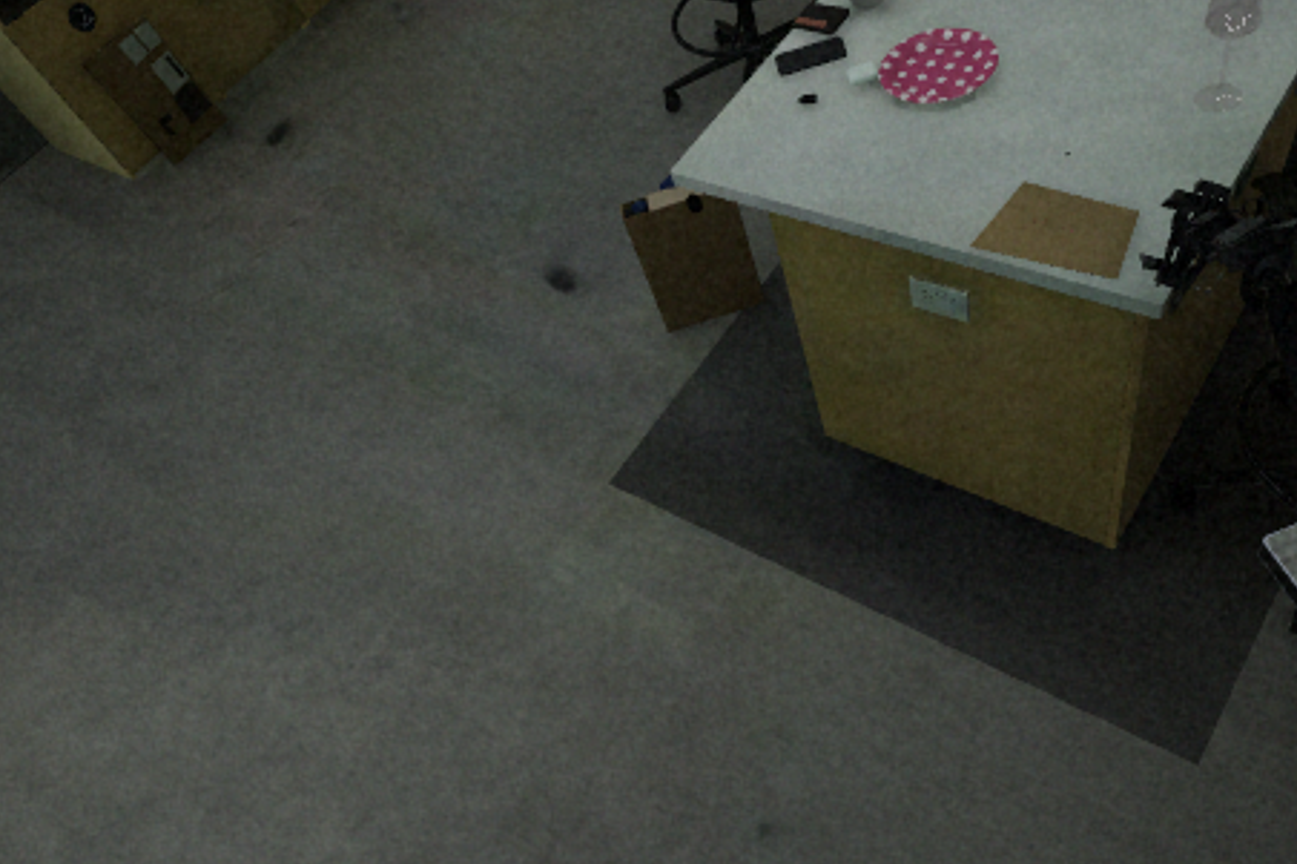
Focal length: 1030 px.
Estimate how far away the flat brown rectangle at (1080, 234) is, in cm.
167.9
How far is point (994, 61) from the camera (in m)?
1.931
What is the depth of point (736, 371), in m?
2.915
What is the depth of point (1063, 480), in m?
2.132
